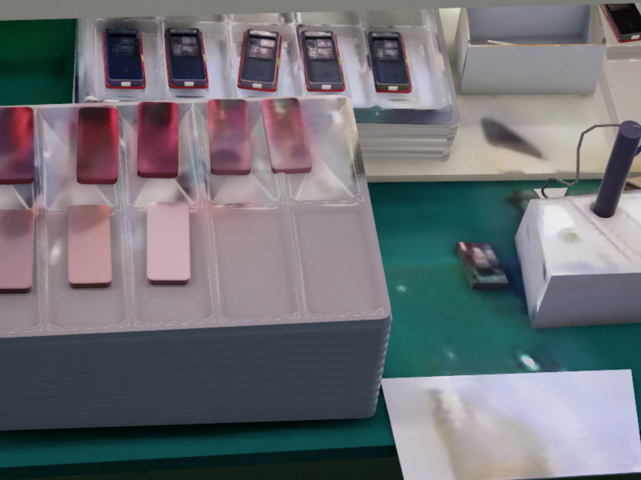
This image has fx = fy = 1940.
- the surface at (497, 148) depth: 2.59 m
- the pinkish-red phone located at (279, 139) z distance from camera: 2.33 m
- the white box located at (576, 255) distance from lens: 2.36 m
